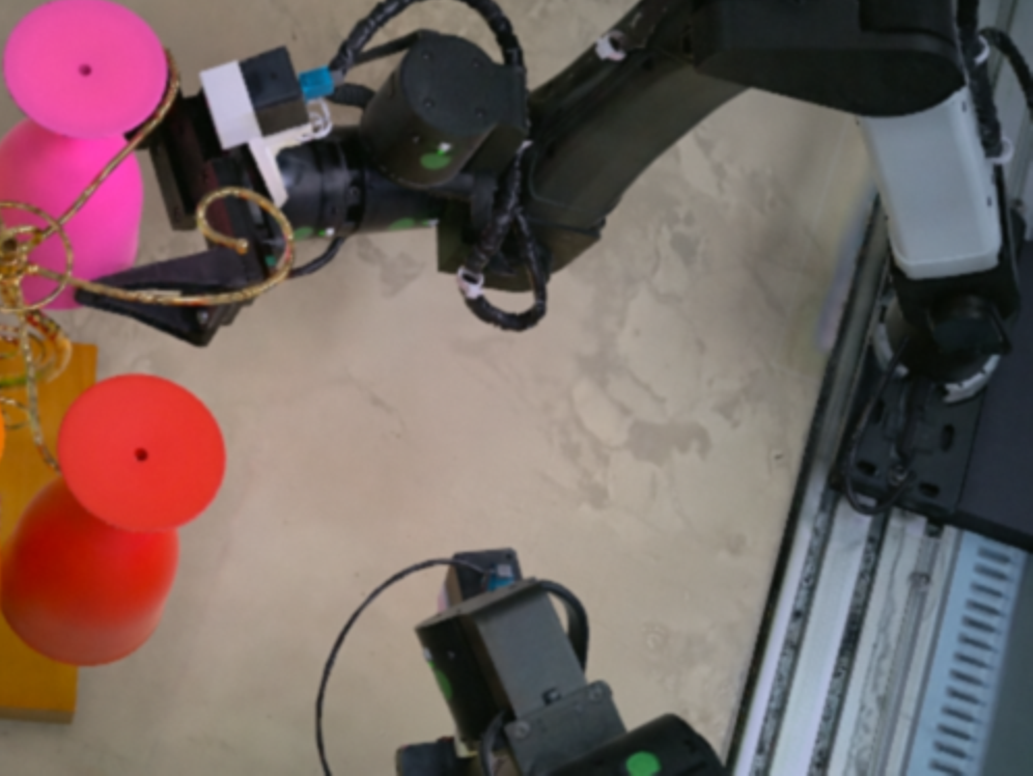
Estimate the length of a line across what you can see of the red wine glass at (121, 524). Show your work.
Actual size ~ 7.1 cm
Endpoints: (41, 487), (180, 552)
Size in the image = sqrt((180 - 41)**2 + (552 - 487)**2) = 153 px
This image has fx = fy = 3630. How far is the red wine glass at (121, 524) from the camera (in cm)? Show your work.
Depth = focal length * actual size / size in the image = 3630 * 7.1 / 153 = 168.5 cm
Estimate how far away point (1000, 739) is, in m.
1.962
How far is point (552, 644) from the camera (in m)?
1.541
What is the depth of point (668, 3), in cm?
170.0
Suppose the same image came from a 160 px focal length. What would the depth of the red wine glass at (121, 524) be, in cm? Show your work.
Depth = focal length * actual size / size in the image = 160 * 7.1 / 153 = 7.4 cm
